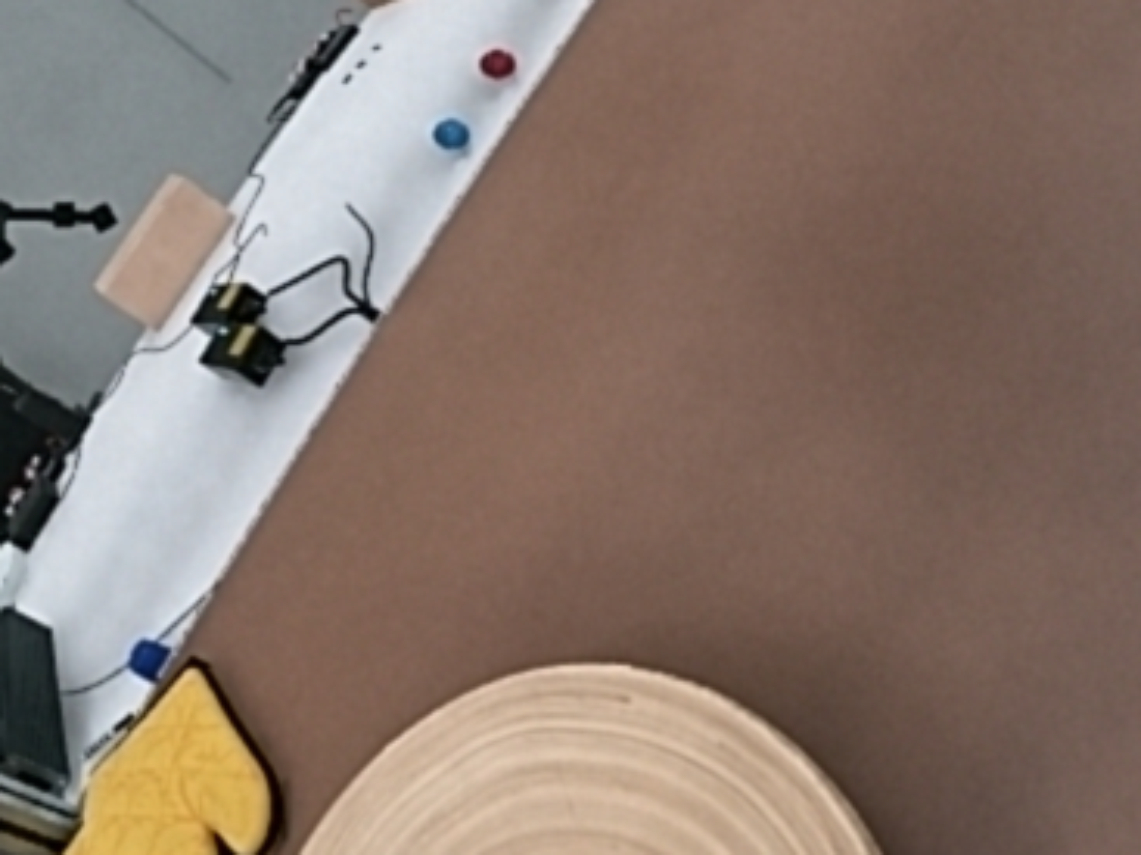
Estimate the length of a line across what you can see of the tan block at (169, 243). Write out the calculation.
True span ~ 17.7 cm
Opposite edges: (124, 310), (205, 192)
Span in the image = sqrt((205 - 124)**2 + (310 - 192)**2) = 143 px
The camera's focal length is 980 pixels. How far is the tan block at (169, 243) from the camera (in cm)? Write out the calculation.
Distance = focal length * true span / span in the image = 980 * 17.7 / 143 = 121.3 cm
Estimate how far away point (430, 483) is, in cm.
55.9
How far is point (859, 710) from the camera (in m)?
0.304
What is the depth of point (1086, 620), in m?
0.263
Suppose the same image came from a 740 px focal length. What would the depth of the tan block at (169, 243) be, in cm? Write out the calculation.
Distance = focal length * true span / span in the image = 740 * 17.7 / 143 = 91.6 cm
